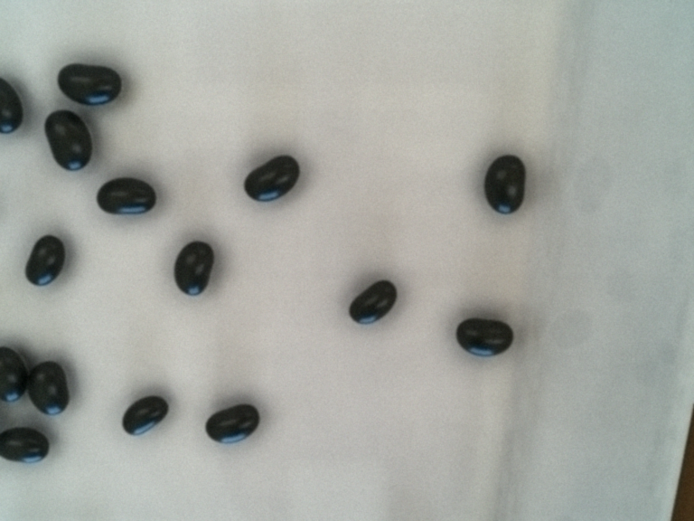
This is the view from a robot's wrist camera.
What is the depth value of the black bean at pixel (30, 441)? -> Close to 14.2 cm.
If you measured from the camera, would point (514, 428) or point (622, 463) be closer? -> It's point (622, 463).
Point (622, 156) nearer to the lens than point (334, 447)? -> Yes
